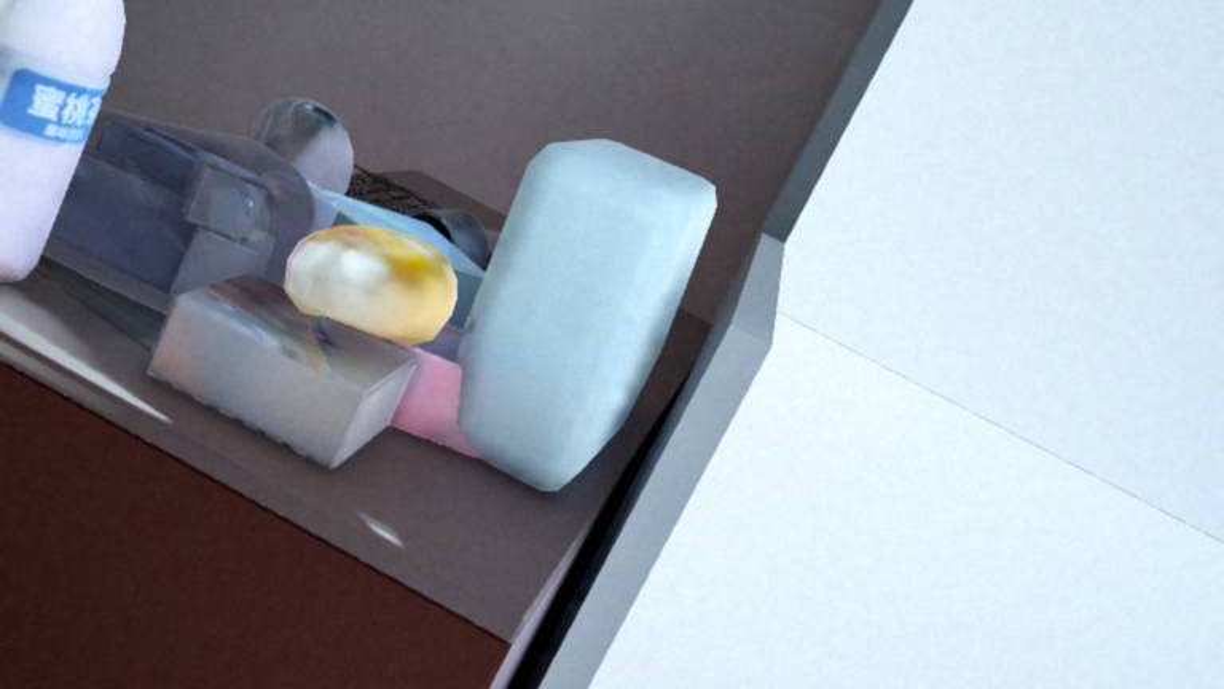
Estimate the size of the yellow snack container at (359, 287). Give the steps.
Real span ~ 9.4 cm
Opposite edges: (291, 253), (455, 304)
Apparent span = sqrt((455 - 291)**2 + (304 - 253)**2) = 172 px
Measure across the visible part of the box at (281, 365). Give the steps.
Real span ~ 15.1 cm
Opposite edges: (170, 307), (390, 422)
Apparent span = sqrt((390 - 170)**2 + (422 - 307)**2) = 248 px
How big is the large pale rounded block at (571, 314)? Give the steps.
Real span ~ 23.1 cm
Opposite edges: (509, 473), (636, 150)
Apparent span = sqrt((636 - 509)**2 + (473 - 150)**2) = 347 px
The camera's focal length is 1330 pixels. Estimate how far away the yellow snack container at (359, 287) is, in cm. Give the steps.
Depth = focal length * real span / apparent span = 1330 * 9.4 / 172 = 72.7 cm
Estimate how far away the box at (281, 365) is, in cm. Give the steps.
Depth = focal length * real span / apparent span = 1330 * 15.1 / 248 = 81.0 cm
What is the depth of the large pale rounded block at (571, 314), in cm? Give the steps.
Depth = focal length * real span / apparent span = 1330 * 23.1 / 347 = 88.5 cm
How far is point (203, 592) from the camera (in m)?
0.725
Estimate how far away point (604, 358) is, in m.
0.828
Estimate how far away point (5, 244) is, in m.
0.755
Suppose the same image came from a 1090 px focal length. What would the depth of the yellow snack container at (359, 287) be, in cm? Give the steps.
Depth = focal length * real span / apparent span = 1090 * 9.4 / 172 = 59.6 cm
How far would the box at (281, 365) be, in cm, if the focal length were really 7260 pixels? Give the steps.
Depth = focal length * real span / apparent span = 7260 * 15.1 / 248 = 442.0 cm
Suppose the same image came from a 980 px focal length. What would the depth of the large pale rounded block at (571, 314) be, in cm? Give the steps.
Depth = focal length * real span / apparent span = 980 * 23.1 / 347 = 65.2 cm
